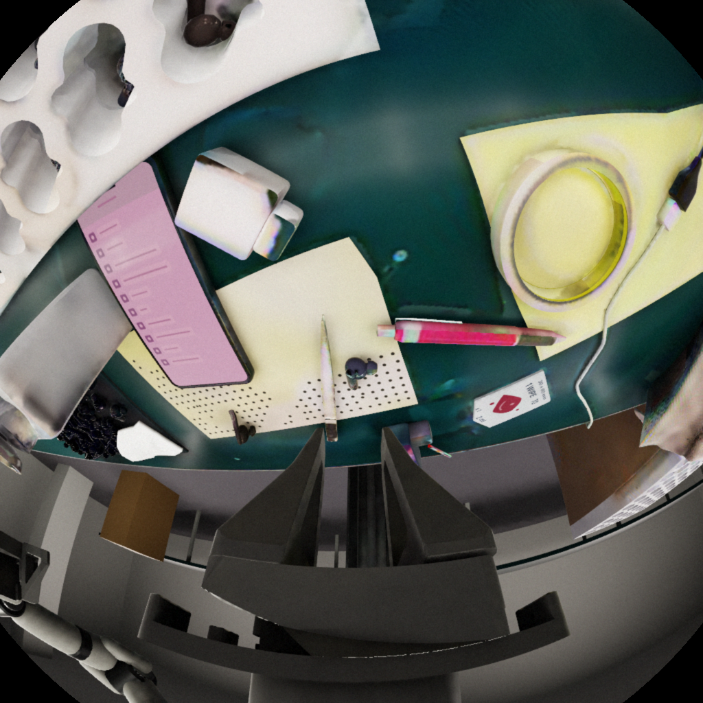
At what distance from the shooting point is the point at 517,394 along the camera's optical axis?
0.228m

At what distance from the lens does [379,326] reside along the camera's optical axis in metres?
0.176

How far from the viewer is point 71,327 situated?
0.419 ft

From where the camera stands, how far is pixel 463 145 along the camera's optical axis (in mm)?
110

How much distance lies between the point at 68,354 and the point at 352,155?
187 mm

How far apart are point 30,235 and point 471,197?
23.2 centimetres

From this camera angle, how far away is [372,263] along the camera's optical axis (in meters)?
0.158

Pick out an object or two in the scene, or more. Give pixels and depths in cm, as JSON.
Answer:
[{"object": "small white block", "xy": [247, 196], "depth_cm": 10.8}, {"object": "pink marker pen", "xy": [433, 336], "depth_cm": 17.3}, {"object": "white cord", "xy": [669, 214], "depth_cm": 10.2}, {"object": "black earbud", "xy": [355, 371], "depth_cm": 19.1}]

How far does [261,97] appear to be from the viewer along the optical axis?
98 mm

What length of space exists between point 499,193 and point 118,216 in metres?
0.201

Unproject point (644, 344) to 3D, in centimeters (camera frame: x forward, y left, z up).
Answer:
(19.0, -27.0, 0.7)

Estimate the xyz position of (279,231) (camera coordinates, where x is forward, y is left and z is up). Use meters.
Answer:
(0.120, 0.030, 0.051)

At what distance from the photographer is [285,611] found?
0.049 metres

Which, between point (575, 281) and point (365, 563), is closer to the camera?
point (575, 281)

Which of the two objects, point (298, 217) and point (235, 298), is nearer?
point (298, 217)

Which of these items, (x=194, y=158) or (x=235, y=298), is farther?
(x=235, y=298)

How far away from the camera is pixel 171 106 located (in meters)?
0.068

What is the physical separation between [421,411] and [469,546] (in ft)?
0.628
